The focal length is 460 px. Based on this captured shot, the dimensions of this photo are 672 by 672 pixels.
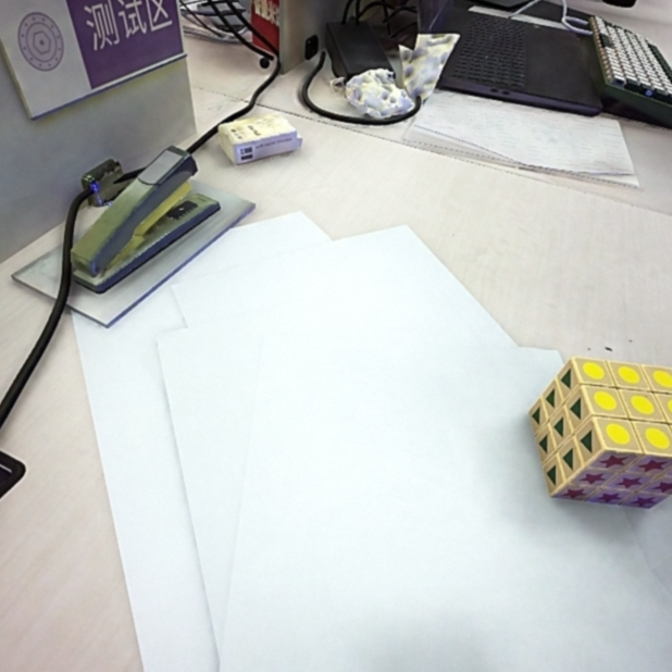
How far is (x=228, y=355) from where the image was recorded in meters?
0.30

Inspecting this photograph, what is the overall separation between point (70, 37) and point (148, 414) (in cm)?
27.9

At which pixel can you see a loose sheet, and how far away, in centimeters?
(273, 274), 35.9 centimeters

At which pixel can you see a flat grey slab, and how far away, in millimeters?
(145, 276), 343 millimeters

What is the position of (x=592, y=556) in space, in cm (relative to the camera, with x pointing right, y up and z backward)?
(13.1, -11.3, -23.8)

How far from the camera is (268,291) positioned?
346 mm

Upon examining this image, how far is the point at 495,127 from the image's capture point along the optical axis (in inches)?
22.64

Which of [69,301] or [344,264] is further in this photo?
[344,264]

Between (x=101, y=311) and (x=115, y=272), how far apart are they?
0.03 metres

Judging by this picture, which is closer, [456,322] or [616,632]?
[616,632]

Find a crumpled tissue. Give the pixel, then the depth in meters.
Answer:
(424, 56), 0.586 meters

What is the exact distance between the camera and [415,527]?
0.24 meters

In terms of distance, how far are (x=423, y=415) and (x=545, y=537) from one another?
8.9 cm

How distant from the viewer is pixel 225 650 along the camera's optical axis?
0.20 meters

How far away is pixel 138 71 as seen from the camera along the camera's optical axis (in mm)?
397

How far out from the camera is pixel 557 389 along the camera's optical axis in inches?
10.27

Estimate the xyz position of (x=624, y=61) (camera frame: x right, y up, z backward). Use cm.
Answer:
(42.2, 40.2, -67.6)

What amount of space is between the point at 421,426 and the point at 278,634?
0.433 ft

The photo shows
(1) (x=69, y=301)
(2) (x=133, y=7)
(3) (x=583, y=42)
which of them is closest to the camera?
(1) (x=69, y=301)

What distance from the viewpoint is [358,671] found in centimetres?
19.7

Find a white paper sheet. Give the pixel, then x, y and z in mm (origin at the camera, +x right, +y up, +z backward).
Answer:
(123, 439), at (-120, -58, -260)
